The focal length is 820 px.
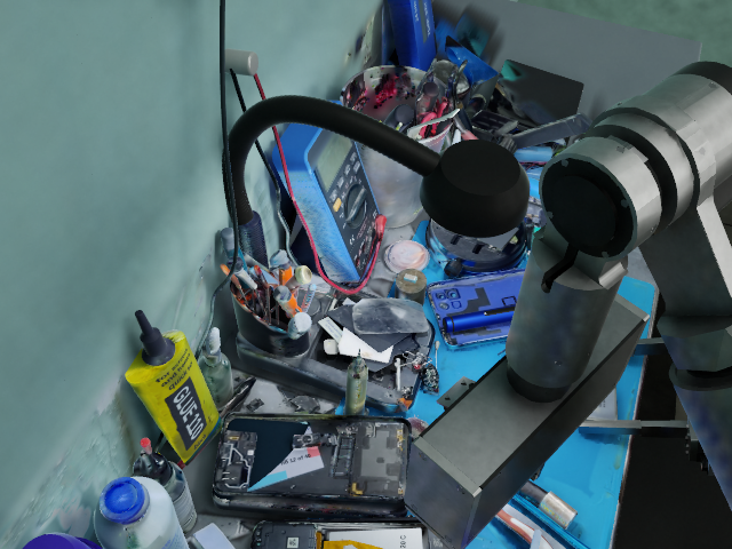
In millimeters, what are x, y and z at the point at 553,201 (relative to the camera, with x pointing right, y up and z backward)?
(80, 31, -350)

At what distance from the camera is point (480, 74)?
101.4cm

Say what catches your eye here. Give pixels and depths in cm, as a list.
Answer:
- pink lid [404,251]: 86.9 cm
- disassembled black phone [374,464]: 70.5 cm
- yellow glue tube [167,400]: 63.0 cm
- slim blue bar [502,313]: 81.4 cm
- black cord [221,52]: 52.9 cm

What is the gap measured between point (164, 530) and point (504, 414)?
0.878 ft

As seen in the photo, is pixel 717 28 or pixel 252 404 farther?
pixel 717 28

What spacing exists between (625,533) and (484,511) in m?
0.821

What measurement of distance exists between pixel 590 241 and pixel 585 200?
0.066 ft

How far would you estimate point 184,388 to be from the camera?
0.637m

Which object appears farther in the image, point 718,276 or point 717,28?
point 717,28

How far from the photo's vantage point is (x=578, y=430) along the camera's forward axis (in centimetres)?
76.0

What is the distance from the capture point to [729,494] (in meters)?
0.386

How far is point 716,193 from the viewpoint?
37.2 cm

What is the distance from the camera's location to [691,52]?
1145 millimetres

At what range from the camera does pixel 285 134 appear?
29.26 inches

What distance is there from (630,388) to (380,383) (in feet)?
0.806

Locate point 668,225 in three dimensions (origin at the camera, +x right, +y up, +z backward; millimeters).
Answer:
(134, 21, -358)

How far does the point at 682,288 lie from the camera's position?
14.62 inches

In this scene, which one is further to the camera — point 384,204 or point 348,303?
point 384,204
